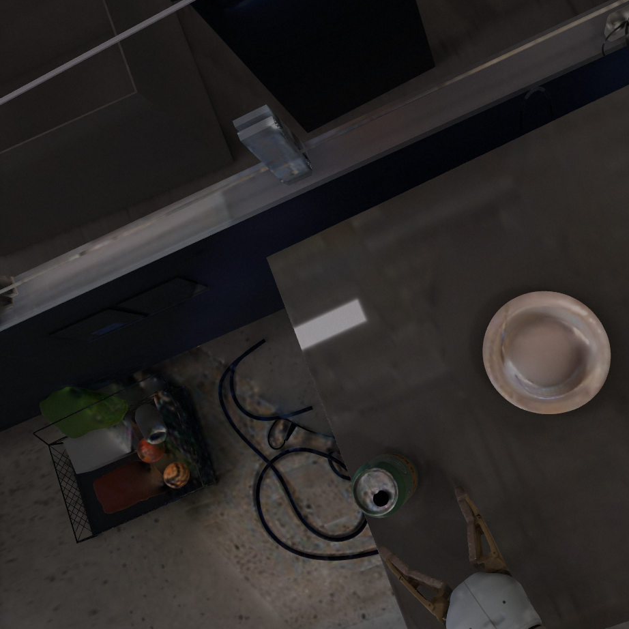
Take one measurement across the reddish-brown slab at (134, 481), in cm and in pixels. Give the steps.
Physical size ≈ 20.5 cm
Edges: (97, 497), (160, 472)
Apparent size = √((160 − 97)² + (497 − 472)²) = 68 px
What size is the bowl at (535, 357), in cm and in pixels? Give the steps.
Physical size ≈ 15.1 cm
Edges: (482, 352), (610, 352)
Apparent size = 610 − 482 = 128 px
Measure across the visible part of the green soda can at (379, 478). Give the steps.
Physical size ≈ 6.4 cm
Edges: (364, 463), (403, 503)
Apparent size = √((403 − 364)² + (503 − 463)²) = 56 px
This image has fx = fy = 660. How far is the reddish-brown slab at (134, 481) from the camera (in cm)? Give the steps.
Depth = focal length × physical size / apparent size = 660 × 20.5 / 68 = 199.0 cm
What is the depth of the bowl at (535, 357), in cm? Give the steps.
Depth = focal length × physical size / apparent size = 660 × 15.1 / 128 = 77.9 cm
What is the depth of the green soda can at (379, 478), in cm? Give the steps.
Depth = focal length × physical size / apparent size = 660 × 6.4 / 56 = 75.4 cm
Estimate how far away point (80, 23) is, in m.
2.100
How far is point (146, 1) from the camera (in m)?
1.882
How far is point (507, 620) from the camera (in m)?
0.657
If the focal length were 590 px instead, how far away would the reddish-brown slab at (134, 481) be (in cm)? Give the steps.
Depth = focal length × physical size / apparent size = 590 × 20.5 / 68 = 177.9 cm
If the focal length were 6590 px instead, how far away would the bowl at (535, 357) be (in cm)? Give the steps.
Depth = focal length × physical size / apparent size = 6590 × 15.1 / 128 = 777.4 cm
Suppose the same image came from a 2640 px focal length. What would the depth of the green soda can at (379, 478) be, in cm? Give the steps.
Depth = focal length × physical size / apparent size = 2640 × 6.4 / 56 = 301.7 cm
